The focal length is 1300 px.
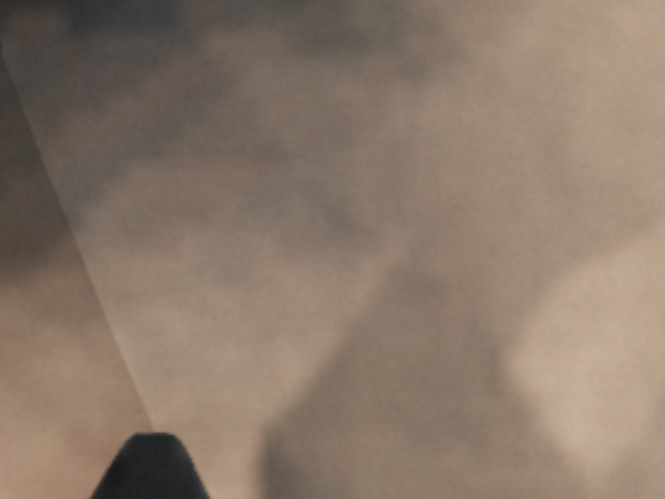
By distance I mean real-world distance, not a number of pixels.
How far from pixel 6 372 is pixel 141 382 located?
0.56 inches

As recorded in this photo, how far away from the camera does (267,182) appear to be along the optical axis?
0.15 metres

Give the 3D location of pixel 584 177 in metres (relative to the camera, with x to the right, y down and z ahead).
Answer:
(0.028, -0.008, 0.149)

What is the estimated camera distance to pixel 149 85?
0.15 meters

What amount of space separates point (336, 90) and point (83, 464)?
0.05 m

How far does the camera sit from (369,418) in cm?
13.4

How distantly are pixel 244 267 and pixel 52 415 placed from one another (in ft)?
0.09

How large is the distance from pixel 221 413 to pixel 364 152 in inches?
1.39

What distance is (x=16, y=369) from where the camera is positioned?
134 mm

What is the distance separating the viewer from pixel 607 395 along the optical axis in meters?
0.14

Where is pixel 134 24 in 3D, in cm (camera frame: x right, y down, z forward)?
(-2.4, -2.8, 15.8)

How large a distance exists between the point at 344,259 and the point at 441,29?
0.03 m

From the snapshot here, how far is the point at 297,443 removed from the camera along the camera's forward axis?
0.13 metres

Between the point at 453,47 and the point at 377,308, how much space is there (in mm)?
36

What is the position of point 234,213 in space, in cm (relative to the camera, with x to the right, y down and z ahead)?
(-1.1, -0.4, 14.5)

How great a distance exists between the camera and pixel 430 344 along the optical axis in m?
0.14

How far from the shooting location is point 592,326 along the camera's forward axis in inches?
5.50

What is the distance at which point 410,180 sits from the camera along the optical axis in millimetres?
148
